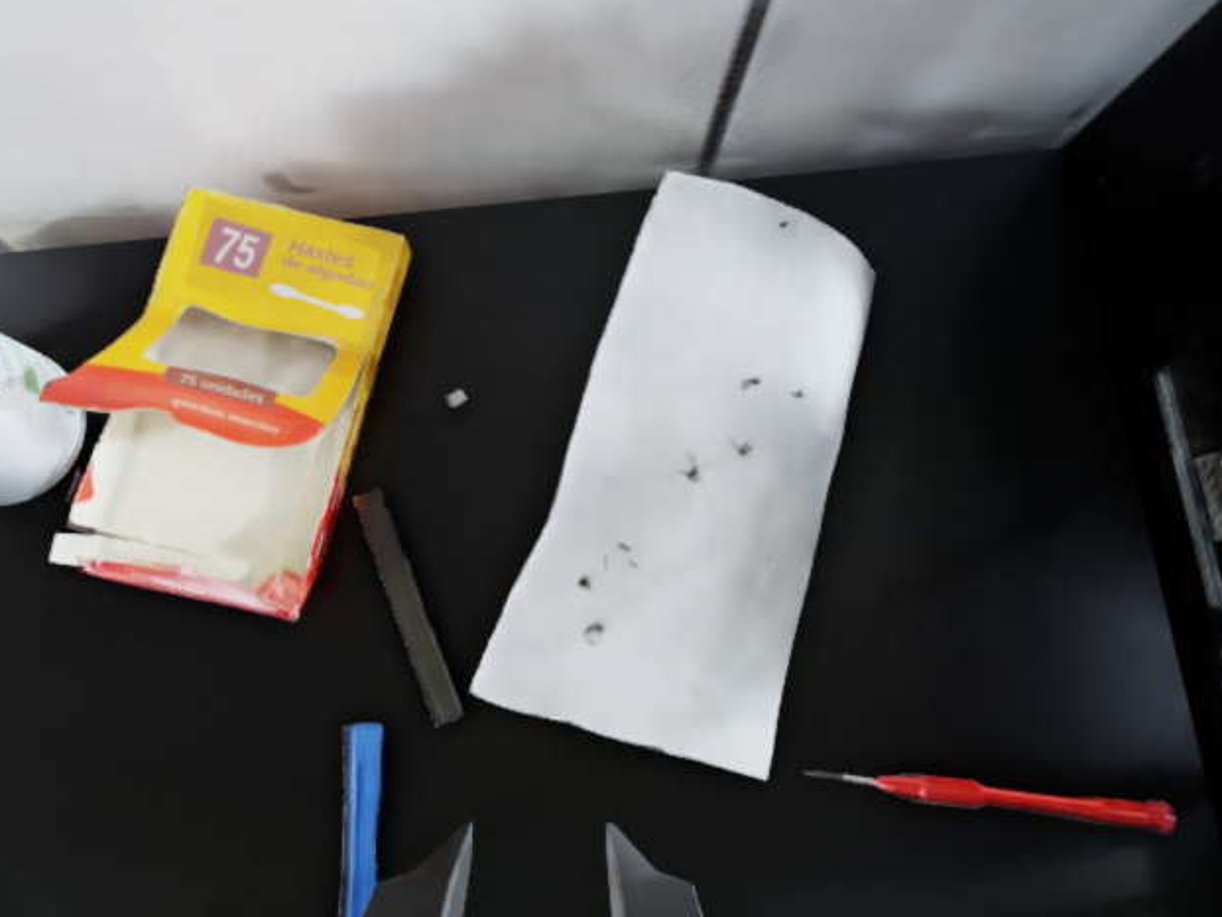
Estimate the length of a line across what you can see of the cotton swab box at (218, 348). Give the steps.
Physical size ≈ 14.7 cm
Edges: (149, 589), (261, 200)
Size in pixels = √((261 − 149)² + (589 − 200)²) = 405 px
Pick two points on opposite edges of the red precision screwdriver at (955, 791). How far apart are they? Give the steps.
Physical size ≈ 12.4 cm
Edges: (802, 772), (1176, 819)
Size in pixels = √((1176 − 802)² + (819 − 772)²) = 377 px
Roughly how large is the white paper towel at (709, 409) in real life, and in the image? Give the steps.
Physical size ≈ 19.1 cm
Edges: (616, 739), (769, 199)
Size in pixels = √((769 − 616)² + (739 − 199)²) = 561 px
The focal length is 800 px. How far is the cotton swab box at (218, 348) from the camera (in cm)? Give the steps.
Depth = focal length × physical size ÷ size in pixels = 800 × 14.7 ÷ 405 = 29.0 cm
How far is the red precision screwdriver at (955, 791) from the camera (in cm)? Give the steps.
Depth = focal length × physical size ÷ size in pixels = 800 × 12.4 ÷ 377 = 26.3 cm
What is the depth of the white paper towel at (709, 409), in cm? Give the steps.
Depth = focal length × physical size ÷ size in pixels = 800 × 19.1 ÷ 561 = 27.2 cm
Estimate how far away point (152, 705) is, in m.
0.285
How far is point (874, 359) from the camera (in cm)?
30.6
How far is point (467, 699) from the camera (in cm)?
28.6
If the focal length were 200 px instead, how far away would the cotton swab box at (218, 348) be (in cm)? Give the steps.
Depth = focal length × physical size ÷ size in pixels = 200 × 14.7 ÷ 405 = 7.3 cm
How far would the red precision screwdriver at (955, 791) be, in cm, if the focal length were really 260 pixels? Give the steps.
Depth = focal length × physical size ÷ size in pixels = 260 × 12.4 ÷ 377 = 8.6 cm
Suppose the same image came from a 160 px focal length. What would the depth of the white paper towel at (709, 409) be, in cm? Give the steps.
Depth = focal length × physical size ÷ size in pixels = 160 × 19.1 ÷ 561 = 5.4 cm
